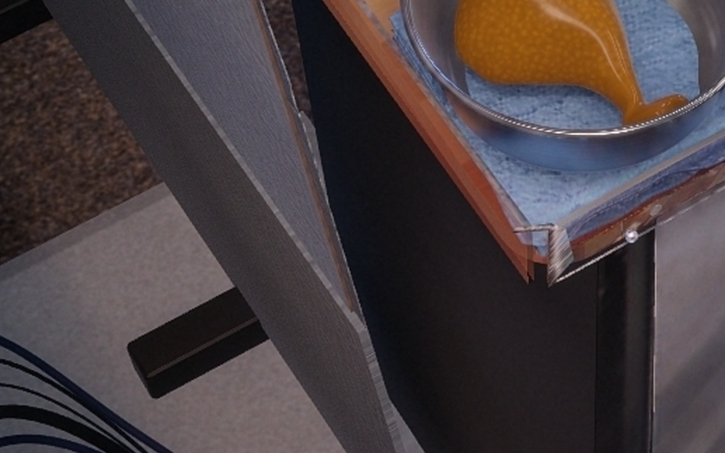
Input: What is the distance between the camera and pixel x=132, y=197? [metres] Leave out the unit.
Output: 1.4
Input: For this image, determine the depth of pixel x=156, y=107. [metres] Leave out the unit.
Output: 1.1
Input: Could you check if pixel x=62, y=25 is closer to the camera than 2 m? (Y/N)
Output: Y
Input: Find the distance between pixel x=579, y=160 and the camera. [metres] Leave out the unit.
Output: 0.7
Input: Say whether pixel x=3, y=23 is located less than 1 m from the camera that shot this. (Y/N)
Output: N
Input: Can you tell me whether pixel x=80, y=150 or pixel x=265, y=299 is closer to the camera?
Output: pixel x=265, y=299
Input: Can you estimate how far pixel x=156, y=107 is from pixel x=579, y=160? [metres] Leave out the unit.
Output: 0.5
